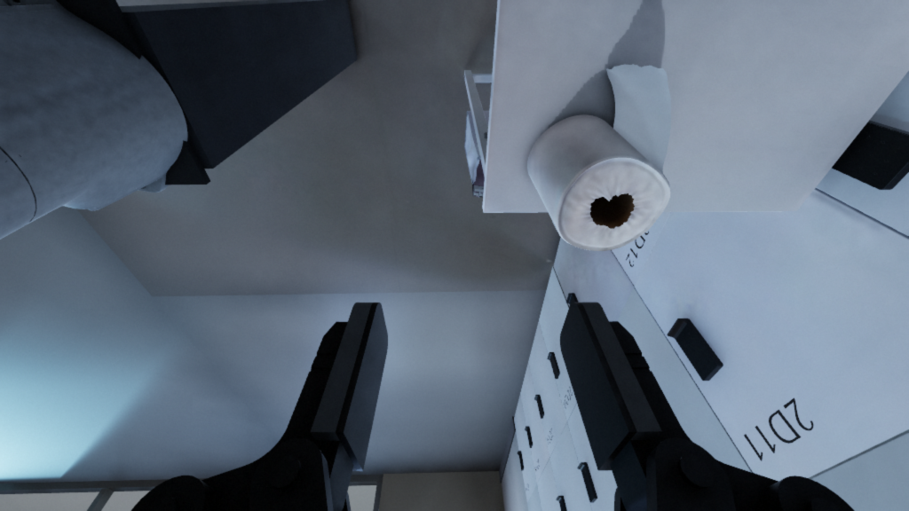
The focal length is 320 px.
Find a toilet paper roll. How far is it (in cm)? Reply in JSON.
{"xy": [583, 200], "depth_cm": 27.1}
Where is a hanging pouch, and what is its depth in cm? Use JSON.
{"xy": [474, 153], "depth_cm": 54.8}
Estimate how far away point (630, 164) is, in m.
0.252
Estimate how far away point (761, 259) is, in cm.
47.6
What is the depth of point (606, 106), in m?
0.325
